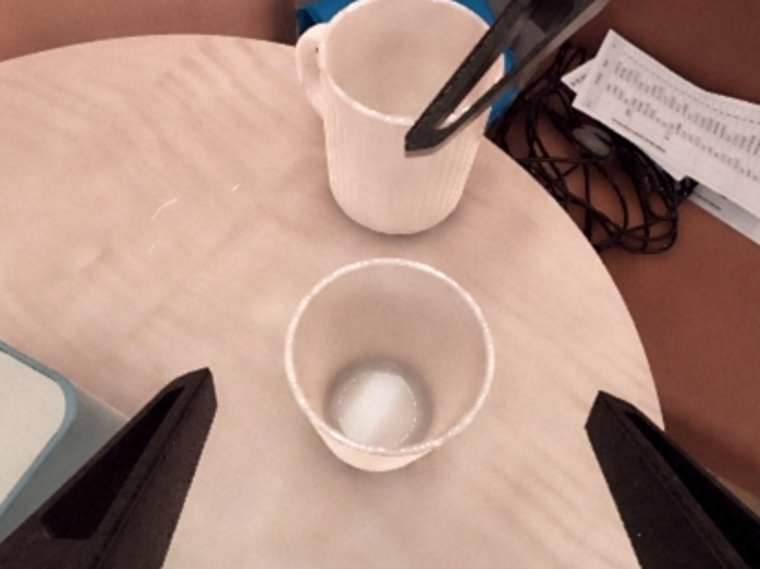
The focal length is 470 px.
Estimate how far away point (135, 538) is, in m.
0.079
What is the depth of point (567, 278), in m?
0.292
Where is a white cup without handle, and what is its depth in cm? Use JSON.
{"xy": [376, 383], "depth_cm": 25.7}
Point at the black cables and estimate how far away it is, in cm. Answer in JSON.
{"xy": [672, 196], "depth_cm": 66.6}
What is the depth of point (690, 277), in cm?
62.9
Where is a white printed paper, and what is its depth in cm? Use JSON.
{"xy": [639, 107], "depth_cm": 67.0}
